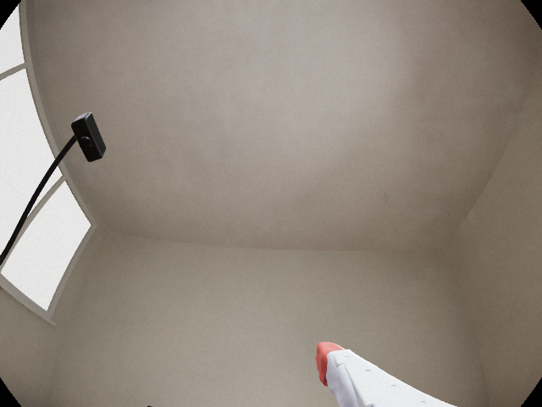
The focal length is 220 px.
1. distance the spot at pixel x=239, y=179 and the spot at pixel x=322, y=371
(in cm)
174 centimeters
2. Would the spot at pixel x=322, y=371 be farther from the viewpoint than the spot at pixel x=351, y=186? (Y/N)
N
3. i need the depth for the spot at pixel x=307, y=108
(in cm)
135 centimeters
